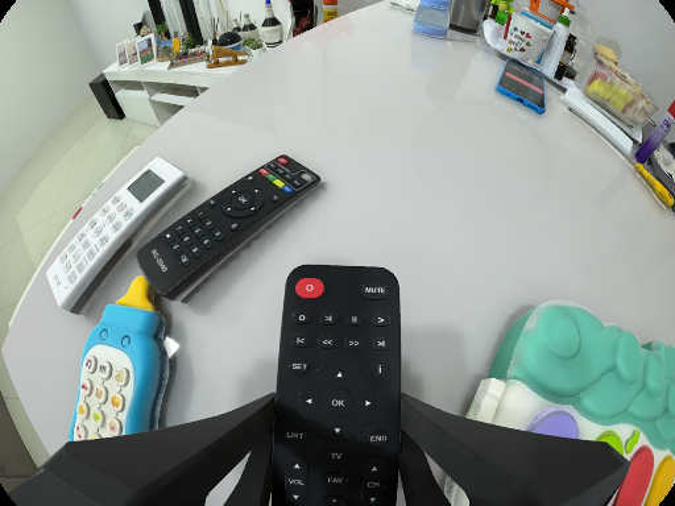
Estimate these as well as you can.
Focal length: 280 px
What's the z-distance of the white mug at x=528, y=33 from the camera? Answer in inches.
Roughly 12.3 inches

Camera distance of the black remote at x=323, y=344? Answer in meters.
Roughly 0.087 meters

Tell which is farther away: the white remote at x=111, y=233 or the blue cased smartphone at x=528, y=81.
The blue cased smartphone

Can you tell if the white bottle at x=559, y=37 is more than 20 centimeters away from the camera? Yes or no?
Yes

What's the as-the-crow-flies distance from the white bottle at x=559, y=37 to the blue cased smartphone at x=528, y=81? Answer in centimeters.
Roughly 14.9 centimeters

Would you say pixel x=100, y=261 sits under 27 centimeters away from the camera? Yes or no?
Yes

